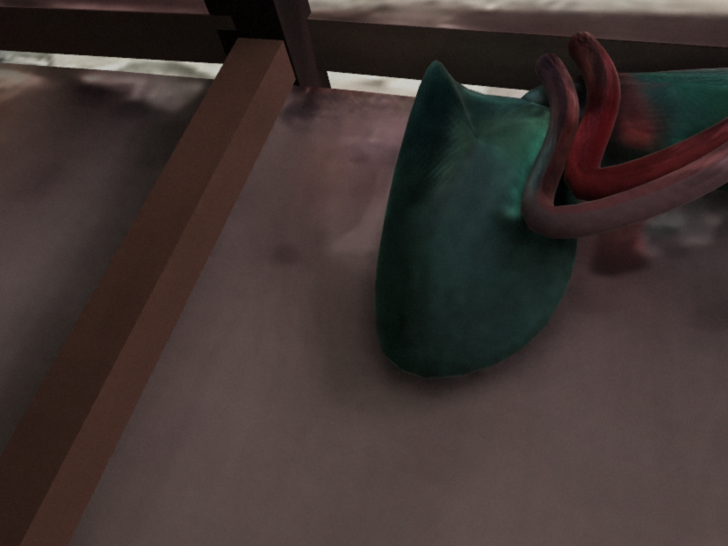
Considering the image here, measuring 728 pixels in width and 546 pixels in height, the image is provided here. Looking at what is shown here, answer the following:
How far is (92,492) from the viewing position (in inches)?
13.27

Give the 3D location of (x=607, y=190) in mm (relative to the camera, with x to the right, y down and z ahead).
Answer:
(100, -34, 311)

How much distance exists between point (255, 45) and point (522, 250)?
22.0cm

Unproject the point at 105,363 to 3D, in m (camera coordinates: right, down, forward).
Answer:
(-0.116, 0.041, 0.339)

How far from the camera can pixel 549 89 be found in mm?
372

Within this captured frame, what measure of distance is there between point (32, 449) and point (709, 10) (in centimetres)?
39.8

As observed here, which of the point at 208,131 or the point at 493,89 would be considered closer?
the point at 208,131

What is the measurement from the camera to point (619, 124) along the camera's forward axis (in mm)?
364

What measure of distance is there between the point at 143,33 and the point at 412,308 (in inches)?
10.98

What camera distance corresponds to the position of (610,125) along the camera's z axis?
33.2cm

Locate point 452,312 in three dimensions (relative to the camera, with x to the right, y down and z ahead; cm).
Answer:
(3.7, 1.6, 31.6)

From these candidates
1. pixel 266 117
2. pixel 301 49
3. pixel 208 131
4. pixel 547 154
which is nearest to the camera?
pixel 547 154

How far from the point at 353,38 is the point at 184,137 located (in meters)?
0.13

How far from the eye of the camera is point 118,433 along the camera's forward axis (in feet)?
1.15

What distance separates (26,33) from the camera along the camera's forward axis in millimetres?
512

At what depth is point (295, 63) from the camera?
1.522 feet

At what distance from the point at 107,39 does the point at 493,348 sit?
1.105ft

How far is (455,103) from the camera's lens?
36.1 cm

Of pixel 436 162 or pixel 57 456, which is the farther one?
pixel 436 162

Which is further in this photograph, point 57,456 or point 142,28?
point 142,28

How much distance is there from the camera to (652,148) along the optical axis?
360 mm

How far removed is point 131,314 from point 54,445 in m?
0.07

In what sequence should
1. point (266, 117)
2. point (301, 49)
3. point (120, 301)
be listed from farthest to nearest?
1. point (301, 49)
2. point (266, 117)
3. point (120, 301)
